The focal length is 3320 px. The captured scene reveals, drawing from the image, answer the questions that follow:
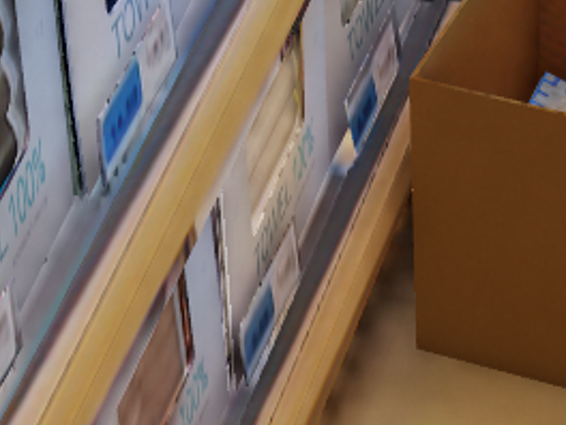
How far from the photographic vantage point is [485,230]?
1875 millimetres

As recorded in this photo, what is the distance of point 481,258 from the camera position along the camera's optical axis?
188.9 cm

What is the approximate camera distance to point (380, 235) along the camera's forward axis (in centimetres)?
186.1

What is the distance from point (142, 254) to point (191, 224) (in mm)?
57

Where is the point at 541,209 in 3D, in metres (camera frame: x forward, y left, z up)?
(1.848, -0.144, 0.002)

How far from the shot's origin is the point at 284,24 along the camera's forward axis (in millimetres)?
1553

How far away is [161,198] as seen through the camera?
142.1cm

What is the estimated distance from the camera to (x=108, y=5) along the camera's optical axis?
1.450 metres

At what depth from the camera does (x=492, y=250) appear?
6.174ft

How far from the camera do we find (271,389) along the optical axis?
1.735m

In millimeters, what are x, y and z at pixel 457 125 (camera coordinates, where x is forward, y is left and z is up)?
(1838, -97, 48)

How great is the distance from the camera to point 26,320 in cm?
136.2

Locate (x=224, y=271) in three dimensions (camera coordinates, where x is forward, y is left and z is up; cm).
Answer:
(171.4, 3.0, -3.0)

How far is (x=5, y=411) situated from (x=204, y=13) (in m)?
0.281
